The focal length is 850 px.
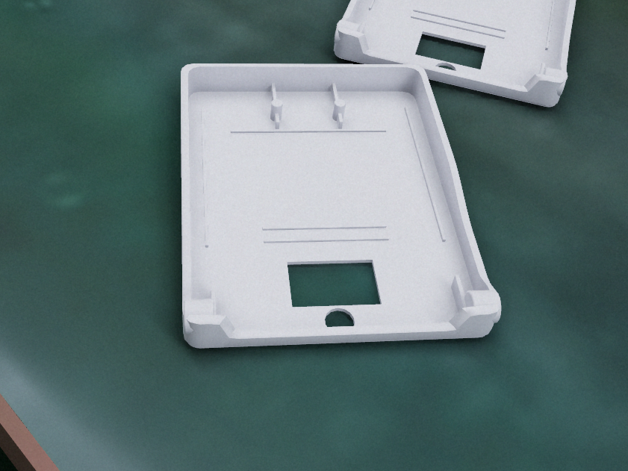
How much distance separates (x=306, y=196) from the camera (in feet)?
0.69

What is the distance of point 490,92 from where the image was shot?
24.5cm

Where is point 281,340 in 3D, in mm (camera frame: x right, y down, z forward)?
(-7, 22, 178)

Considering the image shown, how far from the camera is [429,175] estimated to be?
8.59 inches

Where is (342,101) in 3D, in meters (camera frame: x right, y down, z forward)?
(0.008, -0.036, 0.227)

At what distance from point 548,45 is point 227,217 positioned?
0.12 m

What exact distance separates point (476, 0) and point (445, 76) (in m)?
0.05

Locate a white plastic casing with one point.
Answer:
(502,16)

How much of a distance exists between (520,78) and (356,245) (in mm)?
87

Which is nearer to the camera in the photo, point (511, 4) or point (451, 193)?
point (451, 193)

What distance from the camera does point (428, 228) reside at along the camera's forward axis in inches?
8.10

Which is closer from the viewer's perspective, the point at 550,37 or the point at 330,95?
the point at 330,95

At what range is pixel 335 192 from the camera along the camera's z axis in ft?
0.69

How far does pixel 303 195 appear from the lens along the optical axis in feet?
0.69

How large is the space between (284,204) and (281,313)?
33mm

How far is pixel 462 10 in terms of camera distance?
0.27m

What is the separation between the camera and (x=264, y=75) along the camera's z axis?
0.759 ft
